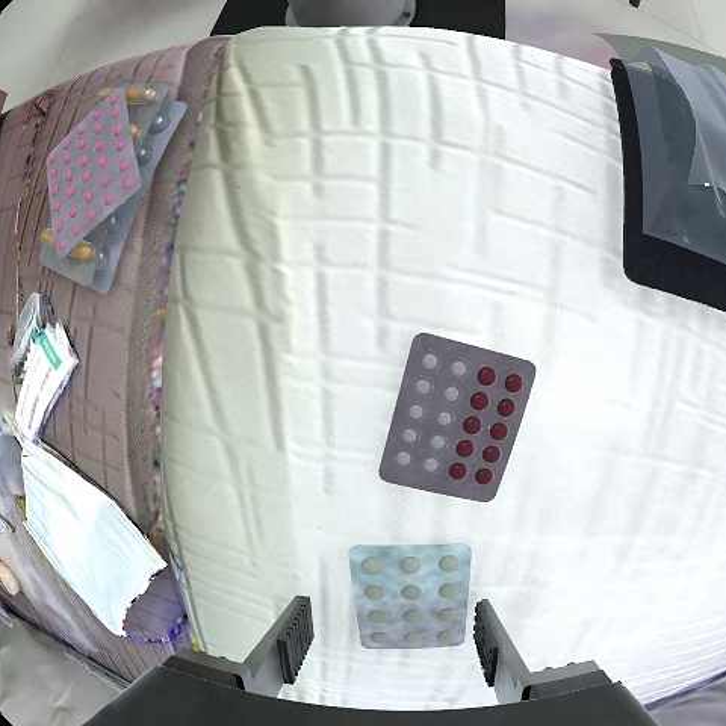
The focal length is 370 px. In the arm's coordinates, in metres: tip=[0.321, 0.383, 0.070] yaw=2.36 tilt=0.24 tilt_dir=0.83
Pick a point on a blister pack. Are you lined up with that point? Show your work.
Blister pack: at (407, 587)
Where the gripper would land: (392, 598)
Gap right in the image: about 0.008 m
Gap up in the image: about 0.009 m
Image right, in the arm's axes = (cos(yaw), sin(yaw)) = (cos(2.36), sin(2.36)) = (-0.710, 0.704)
Image up, in the arm's axes = (-sin(yaw), cos(yaw)) = (-0.704, -0.710)
Move = gap right * image right + gap up * image up = 0.008 * (-0.710, 0.704) + 0.009 * (-0.704, -0.710) = (-0.012, -0.001) m
Target = tip + move = (0.321, 0.383) + (-0.012, -0.001) = (0.309, 0.382) m
Distance to move = sqrt((-0.012)^2 + (-0.001)^2) = 0.012 m
Lined up (within 0.02 m)? 0.012 < 0.02, so yes
